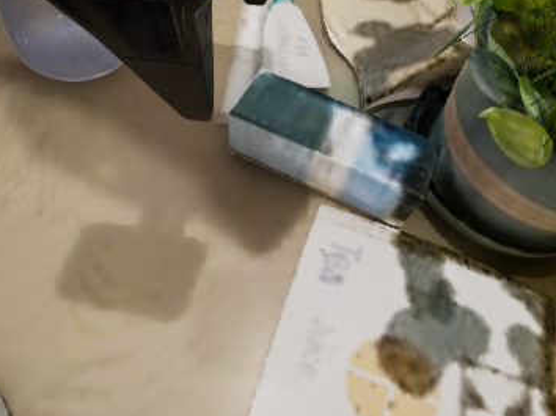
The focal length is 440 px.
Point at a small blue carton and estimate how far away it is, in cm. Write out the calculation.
Location: (380, 160)
Opposite edges: (234, 106), (428, 189)
Span in pixels = √((428 - 234)² + (189 - 106)²) = 211 px
Actual span ≈ 12.3 cm
Distance from the camera = focal length × actual span / span in pixels = 440 × 12.3 / 211 = 25.6 cm
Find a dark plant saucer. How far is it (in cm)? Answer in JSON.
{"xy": [451, 214], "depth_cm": 27.0}
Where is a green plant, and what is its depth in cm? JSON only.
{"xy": [541, 137], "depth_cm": 17.9}
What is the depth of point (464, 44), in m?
0.311
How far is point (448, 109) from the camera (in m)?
0.271
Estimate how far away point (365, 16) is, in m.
0.356
